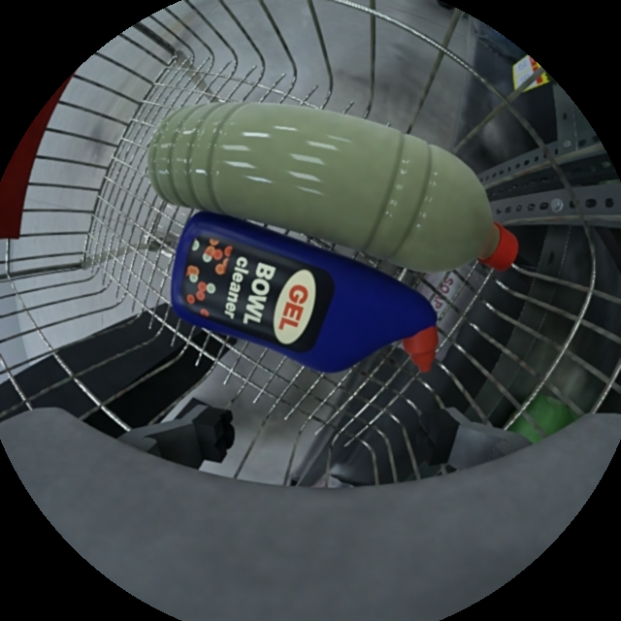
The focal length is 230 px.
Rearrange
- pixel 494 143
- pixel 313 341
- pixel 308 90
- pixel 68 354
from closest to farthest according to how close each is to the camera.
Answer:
pixel 313 341 → pixel 68 354 → pixel 494 143 → pixel 308 90

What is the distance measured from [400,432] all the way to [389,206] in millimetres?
686

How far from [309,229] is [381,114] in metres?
0.648

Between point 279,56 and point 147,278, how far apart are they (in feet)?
2.970

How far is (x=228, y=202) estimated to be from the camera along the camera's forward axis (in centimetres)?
11.3

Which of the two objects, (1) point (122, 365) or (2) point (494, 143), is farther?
(2) point (494, 143)

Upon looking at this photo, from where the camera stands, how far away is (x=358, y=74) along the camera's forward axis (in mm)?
427

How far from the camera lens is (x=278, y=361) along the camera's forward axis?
2.300ft

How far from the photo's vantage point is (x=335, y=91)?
0.458 metres

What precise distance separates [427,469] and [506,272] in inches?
20.51

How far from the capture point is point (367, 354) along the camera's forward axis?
152 millimetres

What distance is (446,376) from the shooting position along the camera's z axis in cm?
52.7

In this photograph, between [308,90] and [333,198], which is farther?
[308,90]

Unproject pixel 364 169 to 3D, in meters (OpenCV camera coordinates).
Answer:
(0.023, -0.061, 0.086)

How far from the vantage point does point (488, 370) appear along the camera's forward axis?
50.8 cm

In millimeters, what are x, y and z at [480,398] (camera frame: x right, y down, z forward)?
(160, 82, 165)

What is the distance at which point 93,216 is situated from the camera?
19.3 cm
